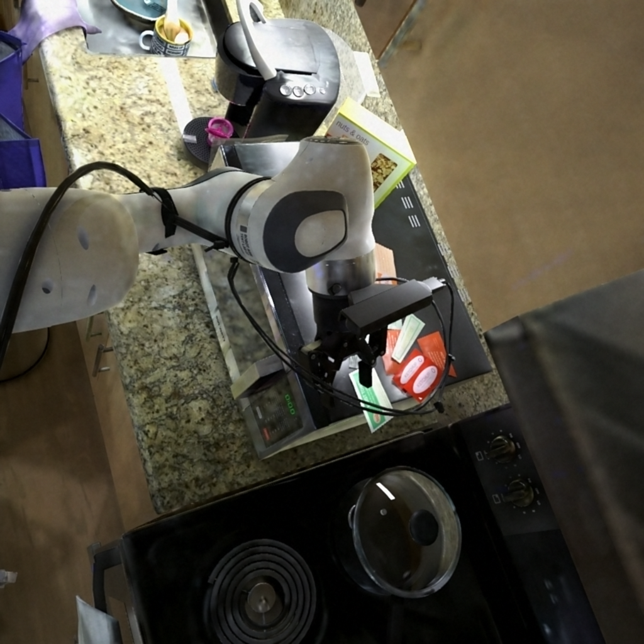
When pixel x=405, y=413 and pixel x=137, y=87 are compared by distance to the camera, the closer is pixel x=405, y=413.
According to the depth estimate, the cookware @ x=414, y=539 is 36.0 inches from the camera.
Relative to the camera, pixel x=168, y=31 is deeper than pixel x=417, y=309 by 28.7 inches.
